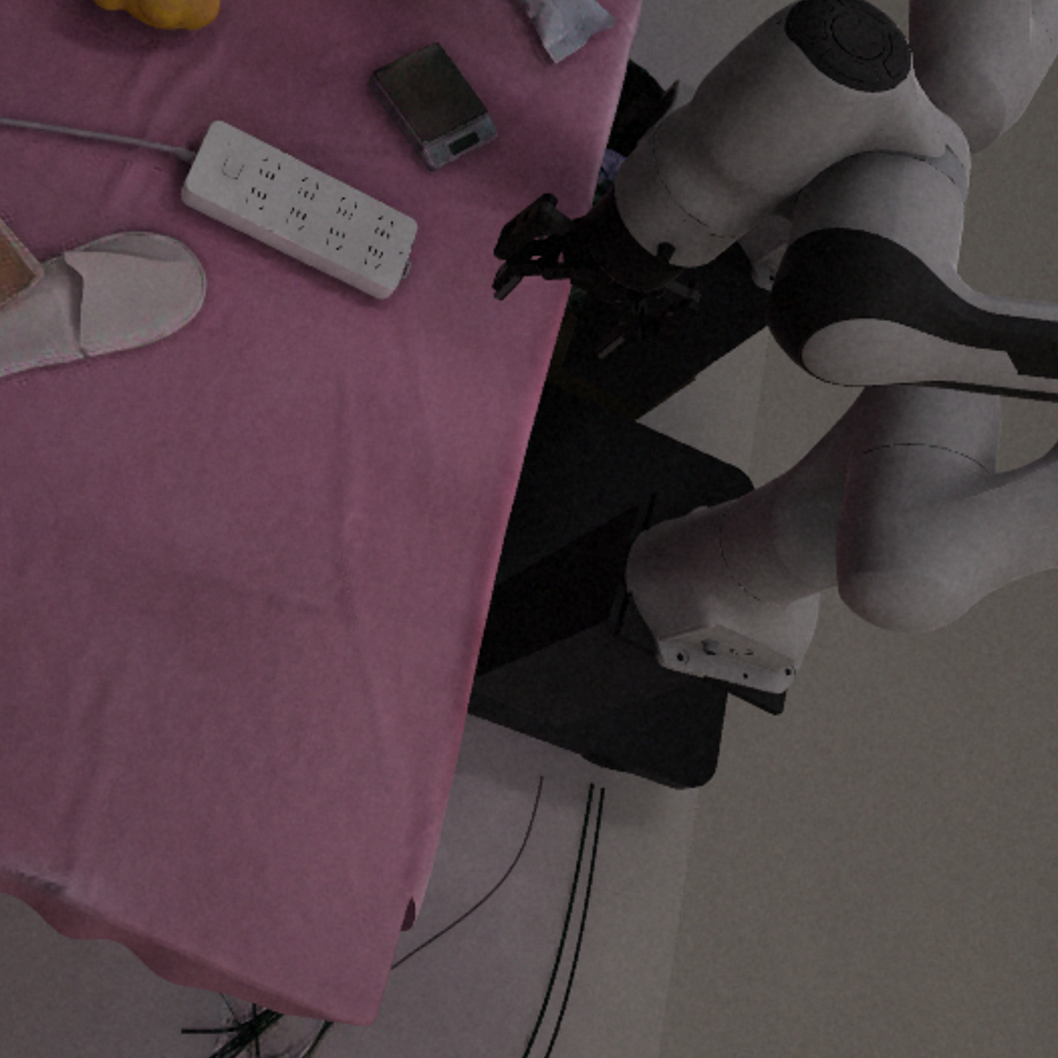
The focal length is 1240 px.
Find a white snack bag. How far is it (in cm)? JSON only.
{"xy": [549, 3], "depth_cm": 143.8}
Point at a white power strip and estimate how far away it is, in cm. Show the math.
Location: (234, 192)
Endpoints: (175, 148), (410, 266)
Size in pixels = sqrt((410 - 175)^2 + (266 - 148)^2) = 263 px
Physical size ≈ 25.6 cm
Distance = focal length * physical size / size in pixels = 1240 * 25.6 / 263 = 120.7 cm
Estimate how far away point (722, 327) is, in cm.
159.3
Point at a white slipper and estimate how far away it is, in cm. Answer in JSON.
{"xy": [71, 319], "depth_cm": 112.9}
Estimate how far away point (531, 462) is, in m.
1.955
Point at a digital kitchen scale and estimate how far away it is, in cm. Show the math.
Location: (434, 89)
Endpoints: (399, 58), (468, 155)
Size in pixels = sqrt((468 - 399)^2 + (155 - 58)^2) = 119 px
Physical size ≈ 12.6 cm
Distance = focal length * physical size / size in pixels = 1240 * 12.6 / 119 = 131.3 cm
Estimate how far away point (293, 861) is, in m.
1.065
